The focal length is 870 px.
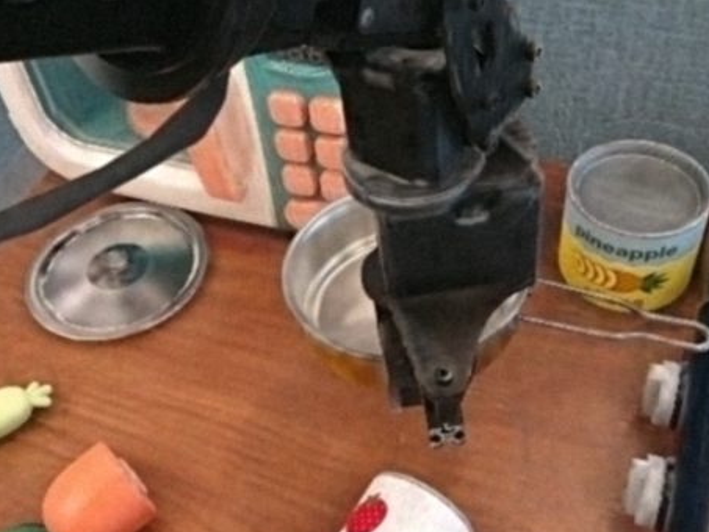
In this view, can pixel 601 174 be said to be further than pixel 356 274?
Yes

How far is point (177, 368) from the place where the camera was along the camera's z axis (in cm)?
42.8

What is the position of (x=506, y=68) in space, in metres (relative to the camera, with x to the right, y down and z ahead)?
(0.038, -0.050, 0.218)

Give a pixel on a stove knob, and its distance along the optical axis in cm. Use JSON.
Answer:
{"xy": [645, 504], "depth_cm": 33.3}

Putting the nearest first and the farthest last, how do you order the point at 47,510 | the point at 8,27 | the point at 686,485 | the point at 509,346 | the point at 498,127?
the point at 8,27 < the point at 498,127 < the point at 686,485 < the point at 47,510 < the point at 509,346

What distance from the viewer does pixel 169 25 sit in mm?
124

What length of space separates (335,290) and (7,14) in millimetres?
275

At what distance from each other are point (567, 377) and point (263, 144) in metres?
0.186

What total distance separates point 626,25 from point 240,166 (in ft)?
0.696

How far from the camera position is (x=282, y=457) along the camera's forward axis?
0.390 metres

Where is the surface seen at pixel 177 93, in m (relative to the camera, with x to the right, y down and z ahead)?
(-0.027, -0.027, 0.135)

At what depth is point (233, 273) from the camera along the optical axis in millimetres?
467

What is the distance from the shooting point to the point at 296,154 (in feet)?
1.396

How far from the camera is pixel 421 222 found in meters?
0.239

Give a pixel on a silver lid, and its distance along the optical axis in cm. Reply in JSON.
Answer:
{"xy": [129, 266], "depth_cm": 47.2}

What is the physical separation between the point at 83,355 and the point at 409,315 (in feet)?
0.779

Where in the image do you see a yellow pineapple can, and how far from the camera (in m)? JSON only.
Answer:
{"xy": [625, 244], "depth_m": 0.391}

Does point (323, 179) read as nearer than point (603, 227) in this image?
No

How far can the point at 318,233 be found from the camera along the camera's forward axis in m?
0.365

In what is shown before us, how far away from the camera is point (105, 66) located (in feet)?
0.469
